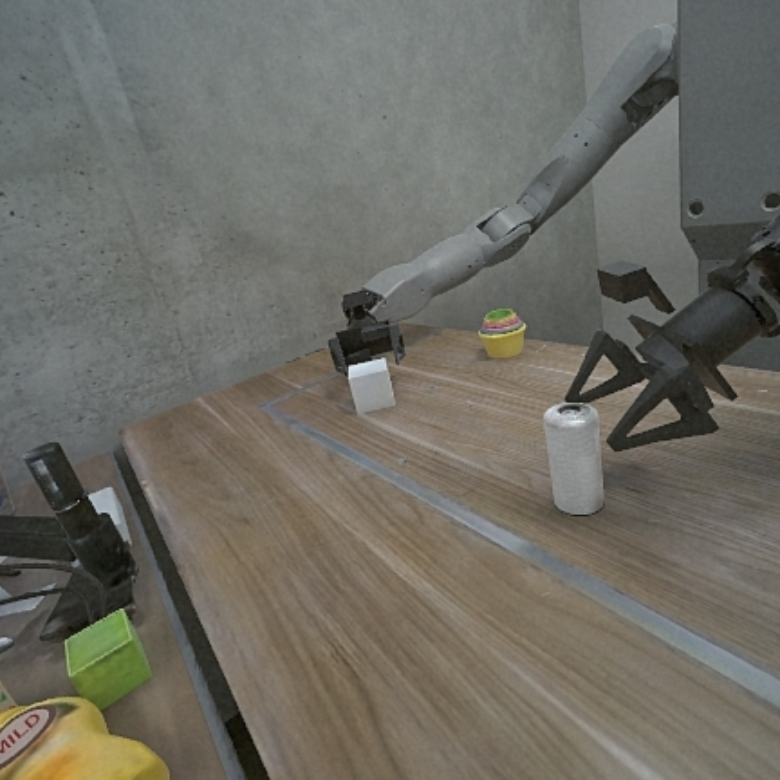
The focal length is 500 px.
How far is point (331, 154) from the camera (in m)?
1.221
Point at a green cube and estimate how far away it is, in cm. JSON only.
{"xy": [103, 674], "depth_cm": 45.0}
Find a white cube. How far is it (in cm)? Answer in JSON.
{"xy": [367, 387], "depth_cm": 83.2}
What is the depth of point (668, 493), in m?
0.491
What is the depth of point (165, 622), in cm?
54.5
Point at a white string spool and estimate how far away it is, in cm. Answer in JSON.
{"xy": [573, 445], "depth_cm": 46.1}
